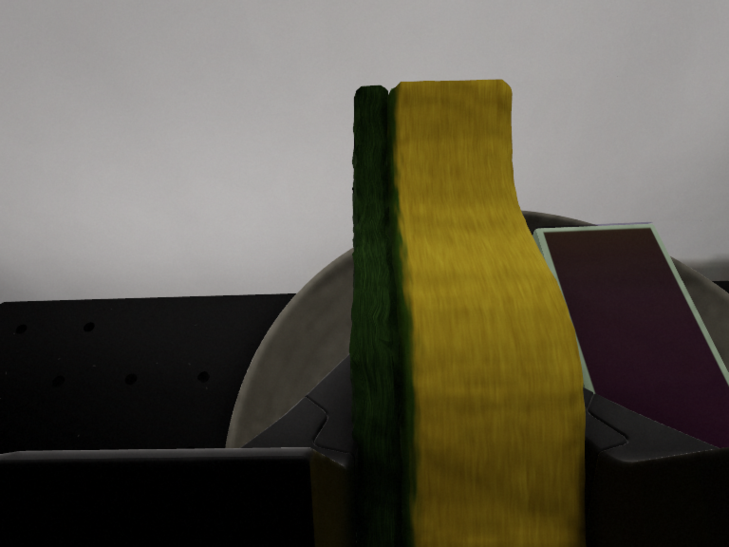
Would the yellow green sponge near [462, 386] be more than 4 inches from the camera in this shot?

no

How far back from the lens is pixel [354, 331] in inches? Number only.

2.5

Estimate depth: pixel [318, 324]. [inches] Number only.

7.5

